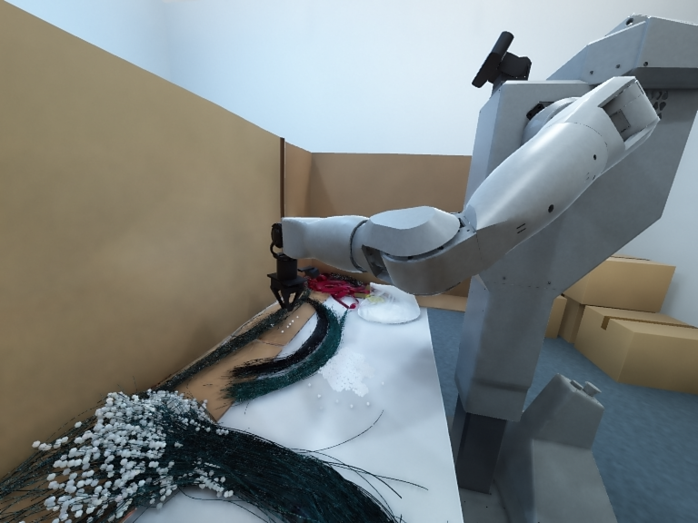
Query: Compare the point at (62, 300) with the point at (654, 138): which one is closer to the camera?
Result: point at (62, 300)
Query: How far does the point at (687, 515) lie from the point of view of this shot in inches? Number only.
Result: 41.8
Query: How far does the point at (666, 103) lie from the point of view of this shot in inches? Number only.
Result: 21.4
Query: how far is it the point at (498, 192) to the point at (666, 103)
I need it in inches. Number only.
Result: 22.2
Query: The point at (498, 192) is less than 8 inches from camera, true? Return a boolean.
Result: false
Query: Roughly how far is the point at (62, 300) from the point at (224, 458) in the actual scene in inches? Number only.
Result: 13.3
